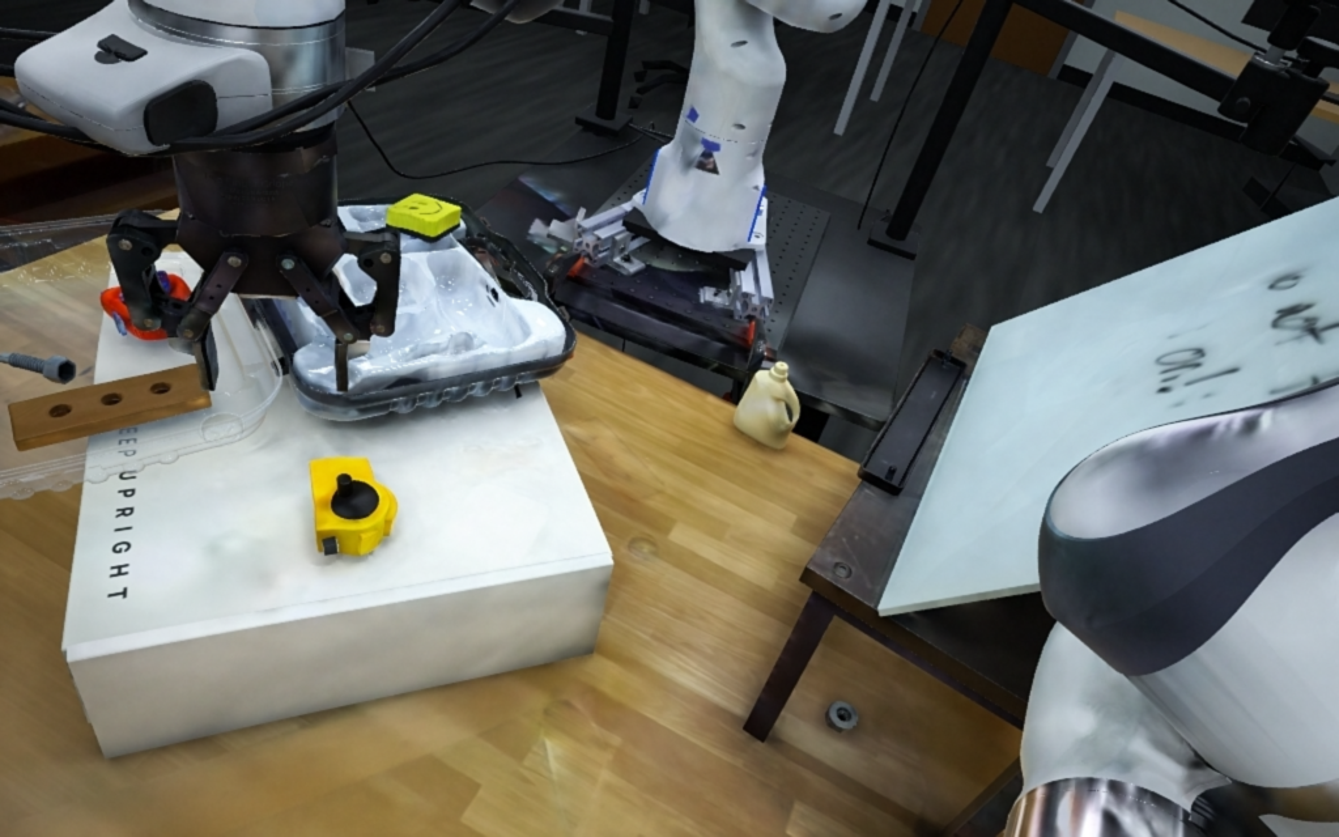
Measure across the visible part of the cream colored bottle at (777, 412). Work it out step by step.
Actual size ≈ 6.2 cm
Opposite edges: (744, 395), (796, 423)
Apparent size = √((796 - 744)² + (423 - 395)²) = 59 px
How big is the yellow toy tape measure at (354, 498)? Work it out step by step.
Actual size ≈ 6.7 cm
Opposite edges: (351, 457), (359, 555)
Apparent size = √((359 - 351)² + (555 - 457)²) = 98 px
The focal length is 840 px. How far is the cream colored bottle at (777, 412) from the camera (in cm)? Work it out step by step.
Distance from the camera = focal length × actual size / apparent size = 840 × 6.2 / 59 = 88.3 cm
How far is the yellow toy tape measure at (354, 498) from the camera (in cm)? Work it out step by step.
Distance from the camera = focal length × actual size / apparent size = 840 × 6.7 / 98 = 57.4 cm
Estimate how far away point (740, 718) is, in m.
0.655
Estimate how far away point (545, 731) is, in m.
0.612
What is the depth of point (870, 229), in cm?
139.1
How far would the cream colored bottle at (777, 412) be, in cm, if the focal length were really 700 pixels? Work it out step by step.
Distance from the camera = focal length × actual size / apparent size = 700 × 6.2 / 59 = 73.6 cm
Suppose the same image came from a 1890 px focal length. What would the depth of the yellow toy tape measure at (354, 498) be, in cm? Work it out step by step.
Distance from the camera = focal length × actual size / apparent size = 1890 × 6.7 / 98 = 129.2 cm
